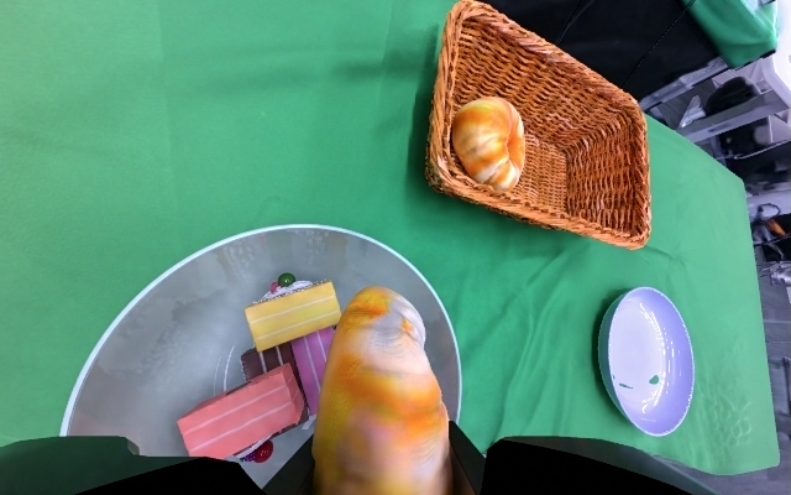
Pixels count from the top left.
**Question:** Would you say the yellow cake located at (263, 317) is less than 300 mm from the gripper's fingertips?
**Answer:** yes

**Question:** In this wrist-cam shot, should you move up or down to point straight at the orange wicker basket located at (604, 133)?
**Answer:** up

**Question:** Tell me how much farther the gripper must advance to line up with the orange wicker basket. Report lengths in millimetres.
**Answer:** 278 mm

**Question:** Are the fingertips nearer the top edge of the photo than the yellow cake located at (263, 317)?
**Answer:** no

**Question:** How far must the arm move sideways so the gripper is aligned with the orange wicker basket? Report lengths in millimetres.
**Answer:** 291 mm to the right

